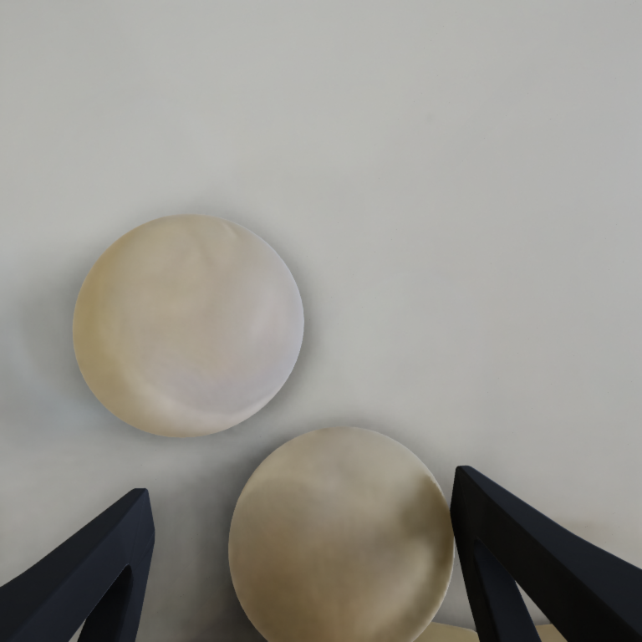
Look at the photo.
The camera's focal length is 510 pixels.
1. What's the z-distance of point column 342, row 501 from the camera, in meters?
0.101
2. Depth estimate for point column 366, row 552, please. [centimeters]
9.7
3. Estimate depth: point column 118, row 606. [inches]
3.7
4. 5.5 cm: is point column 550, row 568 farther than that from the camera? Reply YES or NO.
YES
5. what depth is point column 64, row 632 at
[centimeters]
7.1
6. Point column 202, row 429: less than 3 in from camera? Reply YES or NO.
NO
